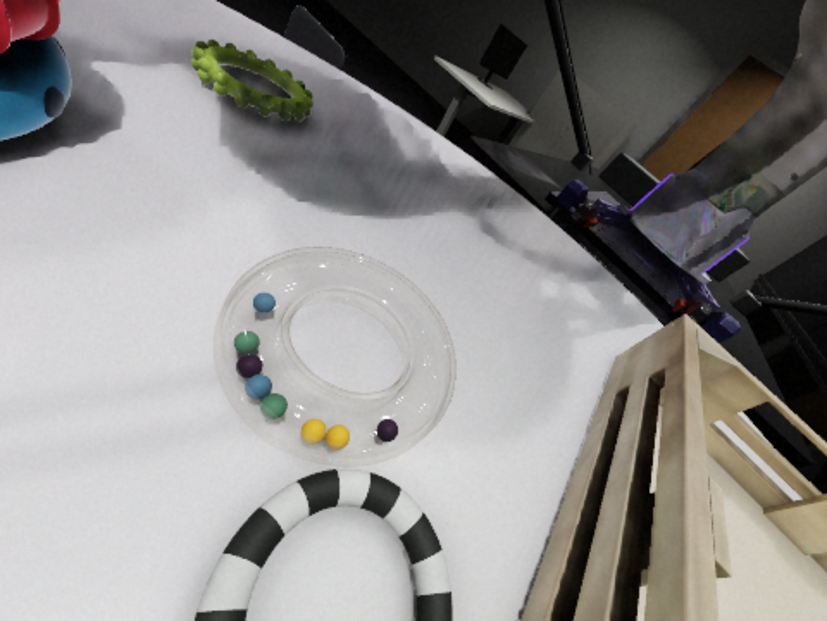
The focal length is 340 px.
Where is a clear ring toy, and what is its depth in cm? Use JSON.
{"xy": [285, 390], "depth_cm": 8.8}
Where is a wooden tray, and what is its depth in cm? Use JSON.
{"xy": [643, 487], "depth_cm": 11.9}
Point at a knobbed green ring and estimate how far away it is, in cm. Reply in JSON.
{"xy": [224, 85], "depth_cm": 19.0}
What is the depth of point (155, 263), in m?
0.12
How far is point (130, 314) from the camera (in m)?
0.10
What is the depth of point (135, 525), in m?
0.08
